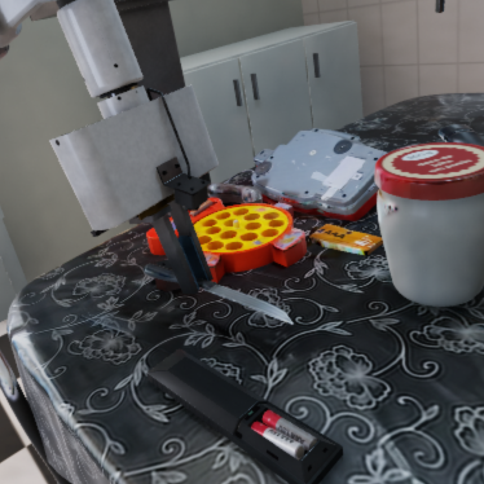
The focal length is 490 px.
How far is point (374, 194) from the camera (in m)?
0.65
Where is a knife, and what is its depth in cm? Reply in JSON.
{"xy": [265, 309], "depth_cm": 44.6}
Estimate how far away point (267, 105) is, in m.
2.16
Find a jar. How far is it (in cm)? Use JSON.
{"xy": [434, 245], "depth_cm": 41.6}
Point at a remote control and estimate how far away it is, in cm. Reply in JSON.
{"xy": [201, 388], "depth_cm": 39.7}
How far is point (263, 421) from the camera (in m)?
0.36
